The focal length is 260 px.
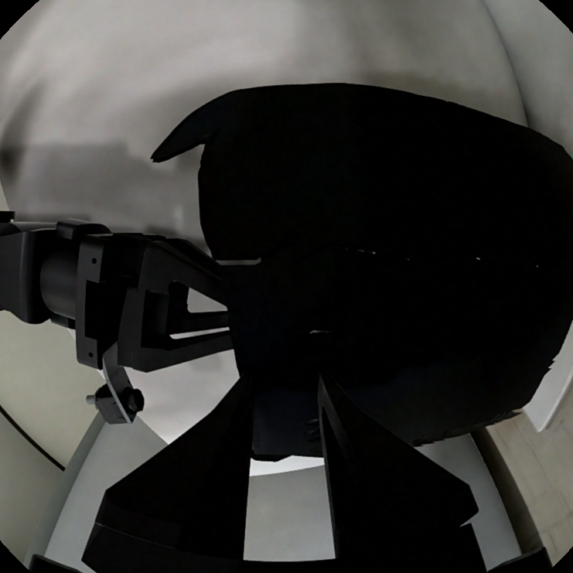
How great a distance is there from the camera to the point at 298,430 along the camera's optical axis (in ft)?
0.398

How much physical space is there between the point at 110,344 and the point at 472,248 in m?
0.188

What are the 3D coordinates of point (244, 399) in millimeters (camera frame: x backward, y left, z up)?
(-82, 14, -38)

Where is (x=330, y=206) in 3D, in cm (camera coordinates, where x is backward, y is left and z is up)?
(-8.2, -1.4, 2.6)

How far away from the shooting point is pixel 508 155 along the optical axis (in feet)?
0.292

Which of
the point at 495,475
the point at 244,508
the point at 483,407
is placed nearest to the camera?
the point at 244,508

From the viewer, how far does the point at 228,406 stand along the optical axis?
7.3 centimetres

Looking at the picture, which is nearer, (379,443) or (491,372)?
(379,443)

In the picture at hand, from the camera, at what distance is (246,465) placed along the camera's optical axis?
7.9 cm

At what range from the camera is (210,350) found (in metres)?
0.134

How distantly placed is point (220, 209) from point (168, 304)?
2.46 inches

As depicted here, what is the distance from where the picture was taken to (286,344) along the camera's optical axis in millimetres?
97

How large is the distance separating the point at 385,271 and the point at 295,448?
0.364 feet

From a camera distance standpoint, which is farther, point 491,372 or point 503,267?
point 491,372

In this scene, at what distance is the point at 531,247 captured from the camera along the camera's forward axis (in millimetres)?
79

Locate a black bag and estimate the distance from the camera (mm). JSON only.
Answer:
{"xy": [271, 155], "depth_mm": 89}

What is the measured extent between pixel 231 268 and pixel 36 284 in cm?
12.8

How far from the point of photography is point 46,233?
104mm
